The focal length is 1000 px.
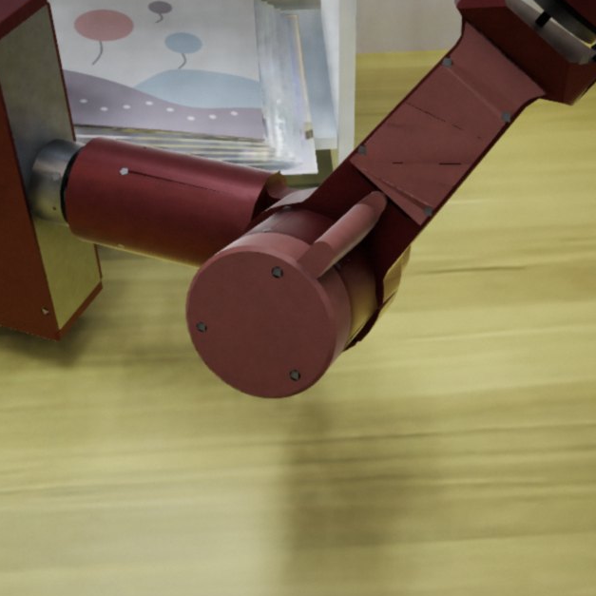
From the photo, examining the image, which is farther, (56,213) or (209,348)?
(56,213)

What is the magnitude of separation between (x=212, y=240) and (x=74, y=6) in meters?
0.26

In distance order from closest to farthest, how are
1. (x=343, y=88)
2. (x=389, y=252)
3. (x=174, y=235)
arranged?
(x=389, y=252), (x=174, y=235), (x=343, y=88)

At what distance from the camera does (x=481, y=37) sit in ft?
1.03

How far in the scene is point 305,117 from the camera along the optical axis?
56.7cm

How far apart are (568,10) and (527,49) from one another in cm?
1.8

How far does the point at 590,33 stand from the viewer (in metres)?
0.31

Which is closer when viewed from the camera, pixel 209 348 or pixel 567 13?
pixel 567 13

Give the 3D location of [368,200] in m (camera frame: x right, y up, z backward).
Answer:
(0.024, 0.034, -0.345)

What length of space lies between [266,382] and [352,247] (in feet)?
0.18

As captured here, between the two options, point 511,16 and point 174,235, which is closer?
point 511,16

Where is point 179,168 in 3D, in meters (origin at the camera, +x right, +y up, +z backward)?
(-0.049, 0.053, -0.411)

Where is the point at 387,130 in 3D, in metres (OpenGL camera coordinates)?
(0.030, 0.056, -0.335)

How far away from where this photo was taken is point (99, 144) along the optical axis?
0.43 m

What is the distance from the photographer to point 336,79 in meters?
0.55

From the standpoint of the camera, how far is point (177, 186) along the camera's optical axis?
40.6cm

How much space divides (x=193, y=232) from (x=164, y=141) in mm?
131

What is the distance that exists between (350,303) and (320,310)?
1.8cm

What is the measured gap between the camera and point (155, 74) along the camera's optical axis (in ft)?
1.79

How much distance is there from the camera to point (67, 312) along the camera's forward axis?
48.6cm

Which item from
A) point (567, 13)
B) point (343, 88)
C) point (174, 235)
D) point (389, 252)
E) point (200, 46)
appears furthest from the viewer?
point (200, 46)

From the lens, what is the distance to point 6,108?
403 mm

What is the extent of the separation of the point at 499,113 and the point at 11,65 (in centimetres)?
19.8
